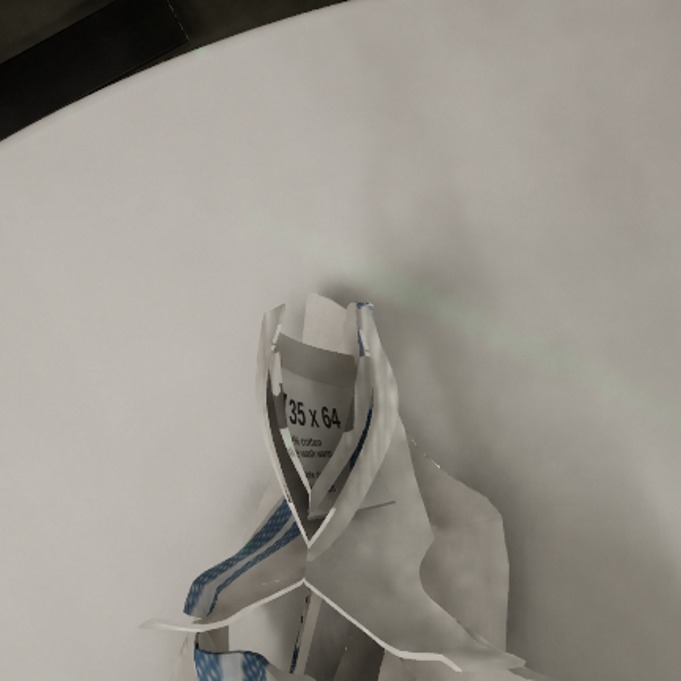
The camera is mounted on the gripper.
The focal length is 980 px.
Question: To grab the point at (486, 21), do I steer left or right?
[A] right
[B] left
Answer: A

Question: If I'm looking through this camera, how far away is the white cloth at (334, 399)?
[A] 24.3 cm
[B] 40.6 cm
Answer: A

Question: In the gripper's frame of reference, is the white cloth up or down from the jaws' axis, and how much?
Answer: 2.0 cm up

